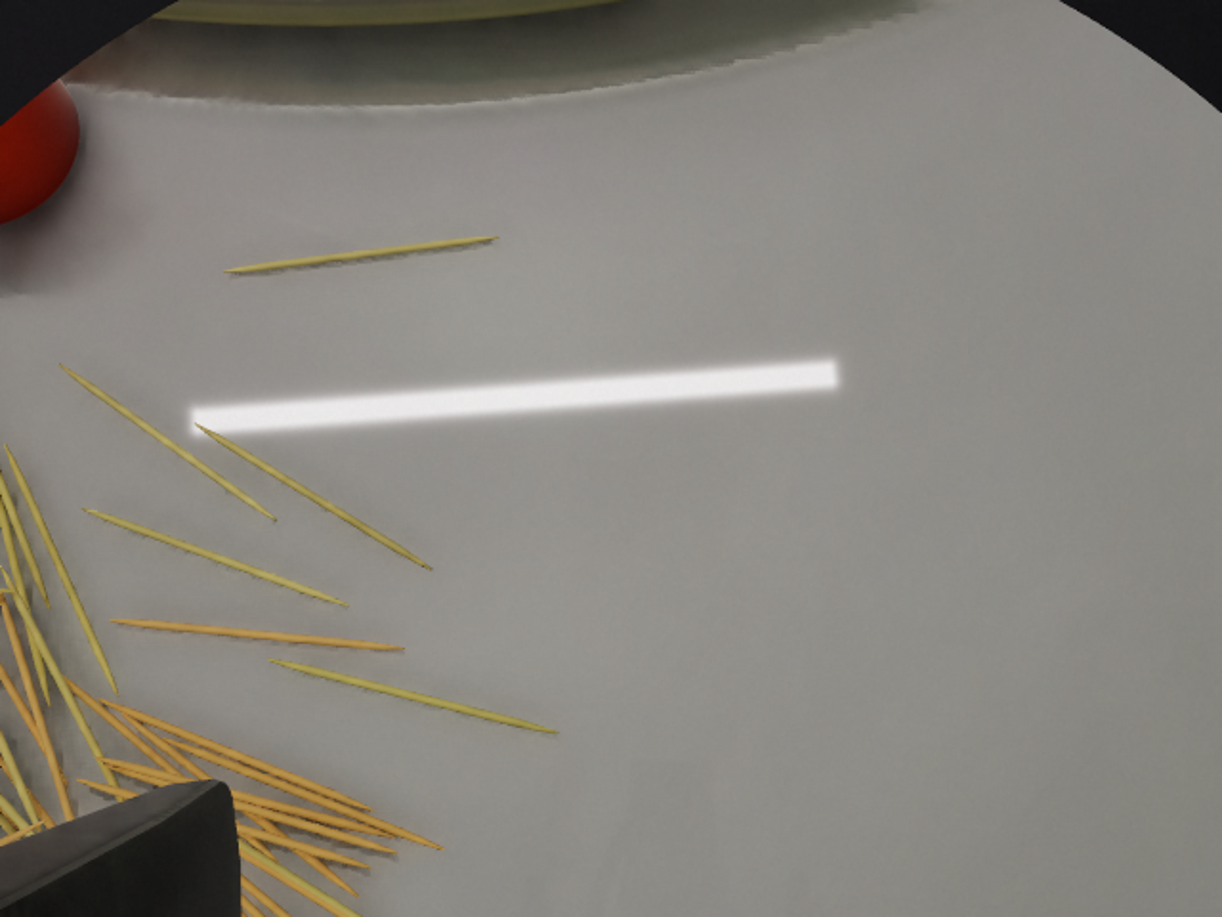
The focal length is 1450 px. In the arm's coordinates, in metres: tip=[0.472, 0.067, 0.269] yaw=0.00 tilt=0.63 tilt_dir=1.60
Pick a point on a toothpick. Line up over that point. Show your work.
Toothpick: pixel (457, 705)
Going straight down, the gripper lands at: (679, 879)
Error right in the image ≈ -0.044 m
Error up in the image ≈ 0.033 m
Image right, in the arm's axes = (cos(yaw), sin(yaw)) = (cos(0.00), sin(0.00)) = (1.000, 0.000)
Image up, in the arm's axes = (-sin(yaw), cos(yaw)) = (0.000, 1.000)
Move = error right * image right + error up * image up = -0.044 * (1.000, 0.000) + 0.033 * (0.000, 1.000) = (-0.044, 0.033) m
New position = tip + move = (0.472, 0.067) + (-0.044, 0.033) = (0.428, 0.100) m
Distance to move = sqrt((-0.044)^2 + 0.033^2) = 0.055 m
Lined up before moving (within 0.02 m)? 0.055 >= 0.02, so no
